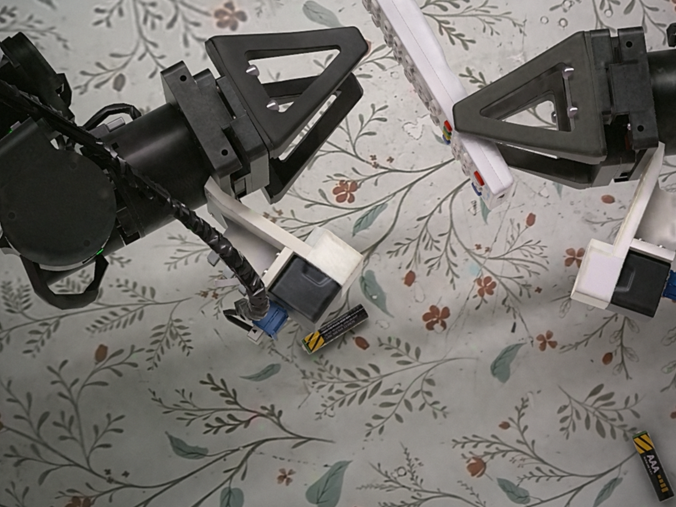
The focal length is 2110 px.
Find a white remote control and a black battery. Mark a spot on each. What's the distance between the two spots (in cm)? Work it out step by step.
White remote control: pixel (416, 30), depth ≈ 112.1 cm
Black battery: pixel (657, 476), depth ≈ 126.9 cm
Gap in the image plane ≈ 28.8 cm
Depth gap = 126.9 - 112.1 = 14.8 cm
Straight-line distance = √(gap in the image plane² + depth gap²) = √(28.8² + 14.8²) = 32.4 cm
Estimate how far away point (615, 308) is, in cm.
112.6
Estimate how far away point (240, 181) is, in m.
1.100
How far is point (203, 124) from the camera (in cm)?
107.6
